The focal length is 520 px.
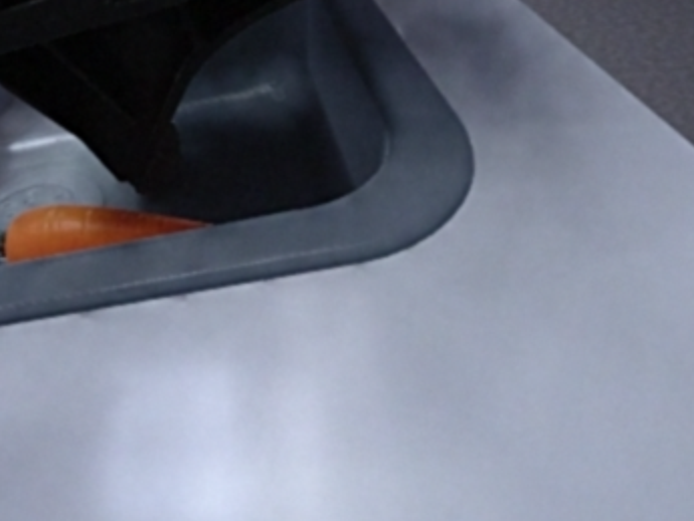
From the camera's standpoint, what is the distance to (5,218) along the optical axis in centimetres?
19.6

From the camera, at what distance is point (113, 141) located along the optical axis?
165mm

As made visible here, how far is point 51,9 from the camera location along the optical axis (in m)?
0.102

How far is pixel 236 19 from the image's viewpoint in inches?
4.41

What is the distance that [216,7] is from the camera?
0.404 feet

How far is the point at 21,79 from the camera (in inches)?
5.00

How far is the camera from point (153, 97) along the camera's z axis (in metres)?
0.148

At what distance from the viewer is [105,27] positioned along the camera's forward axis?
125 millimetres

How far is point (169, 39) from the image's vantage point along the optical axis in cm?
13.0
